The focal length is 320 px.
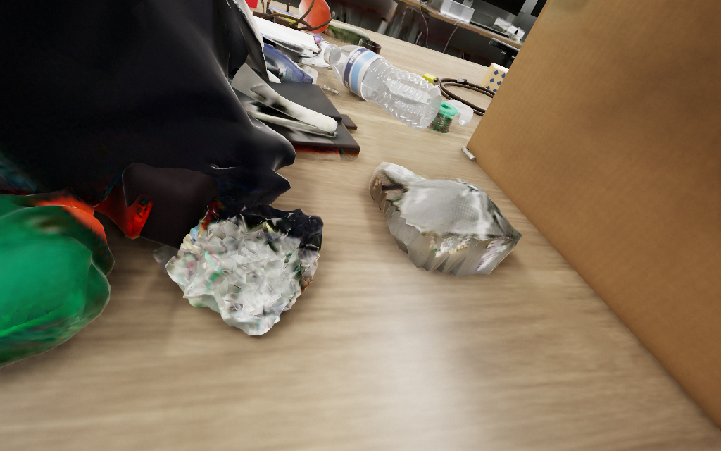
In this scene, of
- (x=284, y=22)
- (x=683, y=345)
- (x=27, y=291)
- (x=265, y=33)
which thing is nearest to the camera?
(x=27, y=291)

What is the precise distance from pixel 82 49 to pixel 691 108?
0.370 metres

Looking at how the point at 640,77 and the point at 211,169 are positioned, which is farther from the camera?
the point at 640,77

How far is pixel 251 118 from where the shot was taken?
0.259m

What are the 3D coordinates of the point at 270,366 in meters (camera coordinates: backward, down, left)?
(-0.157, 0.070, 0.045)

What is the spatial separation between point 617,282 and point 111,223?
37.7cm

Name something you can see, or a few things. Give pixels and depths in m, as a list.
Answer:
- foil wrapper (228, 278): 0.160 m
- crumpled bag (432, 235): 0.223 m
- clear plastic water bottle (411, 99): 0.411 m

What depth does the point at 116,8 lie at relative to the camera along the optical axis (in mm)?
148

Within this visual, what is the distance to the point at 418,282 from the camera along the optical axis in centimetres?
23.0

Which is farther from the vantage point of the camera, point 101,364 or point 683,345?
point 683,345

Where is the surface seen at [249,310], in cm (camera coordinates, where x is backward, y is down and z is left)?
(-15.9, 4.2, 5.5)

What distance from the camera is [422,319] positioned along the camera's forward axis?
20.6cm

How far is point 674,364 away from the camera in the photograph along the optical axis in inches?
9.12

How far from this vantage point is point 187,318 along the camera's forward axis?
0.534ft

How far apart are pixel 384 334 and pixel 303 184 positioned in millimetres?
148

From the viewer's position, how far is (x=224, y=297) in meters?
0.158

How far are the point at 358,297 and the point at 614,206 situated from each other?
237mm

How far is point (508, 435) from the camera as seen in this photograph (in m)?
0.166
